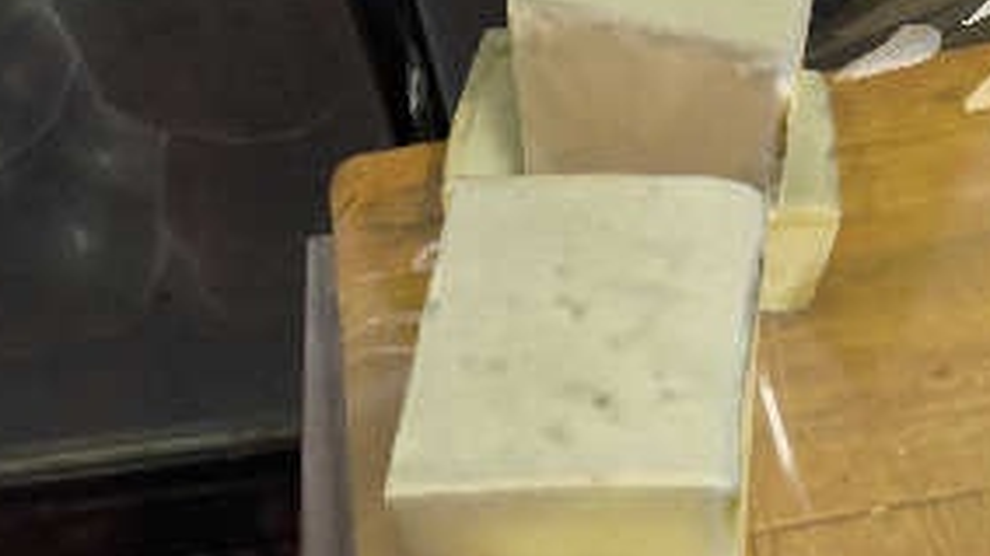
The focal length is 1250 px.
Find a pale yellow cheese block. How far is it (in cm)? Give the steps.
Pixel: (669, 40)
Opposite edges: (507, 11), (804, 57)
Apparent size = √((804 - 507)² + (57 - 11)²) = 301 px
Actual size ≈ 7.7 cm
Distance from the camera = focal length · actual size / apparent size = 1250 · 7.7 / 301 = 32.0 cm
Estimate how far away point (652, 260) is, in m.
0.258
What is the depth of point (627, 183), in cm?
27.4
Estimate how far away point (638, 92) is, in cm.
33.3
